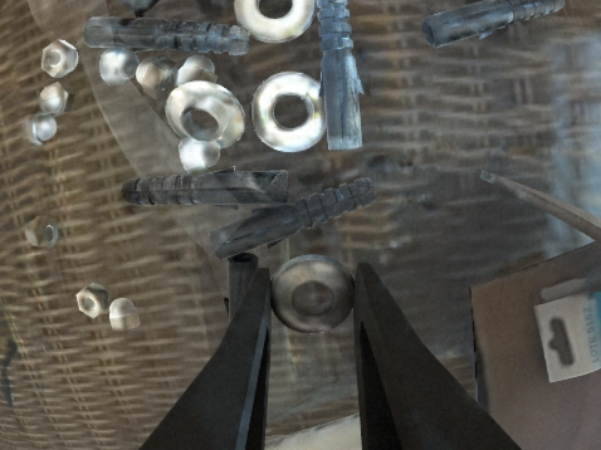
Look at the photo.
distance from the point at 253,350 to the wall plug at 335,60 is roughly 7.7 cm
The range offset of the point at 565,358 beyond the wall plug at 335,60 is 2.0 cm.
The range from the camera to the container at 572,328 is 11.3 cm.
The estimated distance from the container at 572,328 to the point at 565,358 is 1.6 cm.
